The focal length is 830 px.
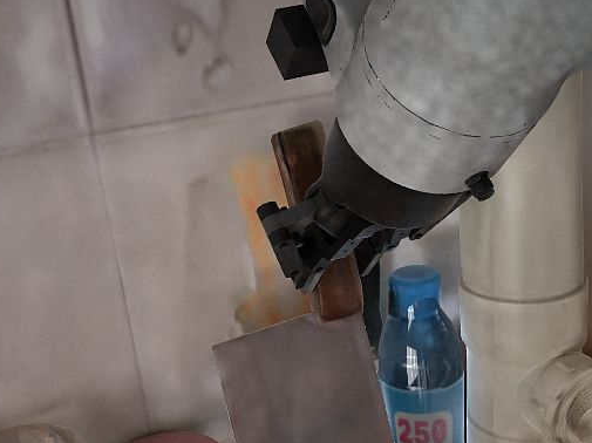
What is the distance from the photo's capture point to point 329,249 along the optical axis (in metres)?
0.469

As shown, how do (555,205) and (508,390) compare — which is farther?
(508,390)

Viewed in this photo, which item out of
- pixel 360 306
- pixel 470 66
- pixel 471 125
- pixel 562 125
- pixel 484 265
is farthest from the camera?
pixel 360 306

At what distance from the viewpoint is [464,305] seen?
53.2cm

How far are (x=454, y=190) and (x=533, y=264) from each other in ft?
0.476

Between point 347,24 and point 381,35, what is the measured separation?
0.118 feet

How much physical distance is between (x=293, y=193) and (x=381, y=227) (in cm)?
7.2

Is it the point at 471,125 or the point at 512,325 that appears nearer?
the point at 471,125

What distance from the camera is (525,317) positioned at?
0.501 meters

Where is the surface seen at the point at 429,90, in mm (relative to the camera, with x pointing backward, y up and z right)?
(-324, 51, 52)

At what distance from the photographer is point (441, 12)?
0.293 metres

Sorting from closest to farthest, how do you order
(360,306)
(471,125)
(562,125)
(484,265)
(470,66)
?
(470,66), (471,125), (562,125), (484,265), (360,306)

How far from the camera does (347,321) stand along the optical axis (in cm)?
54.2

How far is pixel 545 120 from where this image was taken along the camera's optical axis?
47.1 centimetres

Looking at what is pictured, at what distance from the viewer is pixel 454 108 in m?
0.325

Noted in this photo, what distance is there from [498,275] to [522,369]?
63mm

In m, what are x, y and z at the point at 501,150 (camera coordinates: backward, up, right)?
(-0.352, 0.030, 0.087)

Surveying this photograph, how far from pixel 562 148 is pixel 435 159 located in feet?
0.523

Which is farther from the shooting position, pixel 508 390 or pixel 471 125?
pixel 508 390

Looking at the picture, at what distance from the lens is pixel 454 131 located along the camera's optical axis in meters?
0.333

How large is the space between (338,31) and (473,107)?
3.33 inches

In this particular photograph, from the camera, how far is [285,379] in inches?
20.88

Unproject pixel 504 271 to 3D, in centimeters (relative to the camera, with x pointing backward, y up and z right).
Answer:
(-50.0, -3.0, 12.6)
